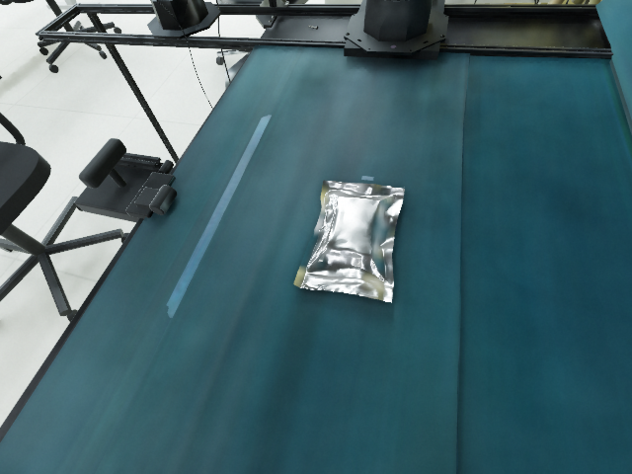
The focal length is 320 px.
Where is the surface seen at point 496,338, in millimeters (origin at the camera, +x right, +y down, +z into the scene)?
(196, 111, 363)

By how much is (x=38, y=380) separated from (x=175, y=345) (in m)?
0.174

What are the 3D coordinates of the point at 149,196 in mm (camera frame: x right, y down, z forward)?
(-266, -65, 489)

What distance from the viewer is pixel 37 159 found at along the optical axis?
97.6 cm

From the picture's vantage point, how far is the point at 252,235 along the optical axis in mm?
455

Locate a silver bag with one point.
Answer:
(356,260)

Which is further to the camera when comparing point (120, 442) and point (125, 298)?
point (125, 298)

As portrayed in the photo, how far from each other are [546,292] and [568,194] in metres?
0.164

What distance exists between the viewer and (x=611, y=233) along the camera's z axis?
424 mm

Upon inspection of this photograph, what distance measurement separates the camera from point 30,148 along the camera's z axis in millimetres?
1009

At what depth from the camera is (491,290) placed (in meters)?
0.392

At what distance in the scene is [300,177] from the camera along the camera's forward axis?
20.08 inches

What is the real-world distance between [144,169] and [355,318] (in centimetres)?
45.0

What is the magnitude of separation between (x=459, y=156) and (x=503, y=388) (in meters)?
0.330

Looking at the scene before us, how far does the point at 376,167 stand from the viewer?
511 mm

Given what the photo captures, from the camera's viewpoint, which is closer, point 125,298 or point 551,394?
point 551,394

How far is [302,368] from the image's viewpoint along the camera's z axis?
0.355 m

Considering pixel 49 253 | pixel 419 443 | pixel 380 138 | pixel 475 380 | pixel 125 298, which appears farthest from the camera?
pixel 49 253
